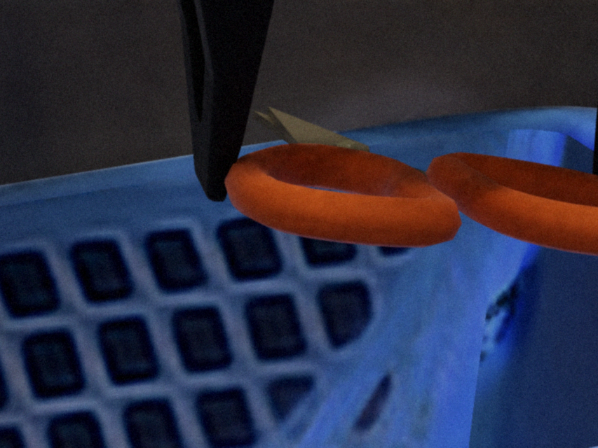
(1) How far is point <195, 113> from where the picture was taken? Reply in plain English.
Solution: Point <195, 113> lies at roughly 0.528 meters from the camera.
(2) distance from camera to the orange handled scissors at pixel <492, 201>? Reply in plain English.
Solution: The image puts the orange handled scissors at pixel <492, 201> at a depth of 0.509 meters.
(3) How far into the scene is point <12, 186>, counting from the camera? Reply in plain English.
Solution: The range from the camera to point <12, 186> is 0.784 meters.
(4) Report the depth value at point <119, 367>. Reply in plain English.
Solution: The distance from the camera to point <119, 367> is 0.779 meters.
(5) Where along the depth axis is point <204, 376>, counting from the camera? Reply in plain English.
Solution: The distance from the camera to point <204, 376> is 0.781 meters.
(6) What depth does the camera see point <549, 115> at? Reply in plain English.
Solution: The distance between the camera and point <549, 115> comes out to 0.772 meters.
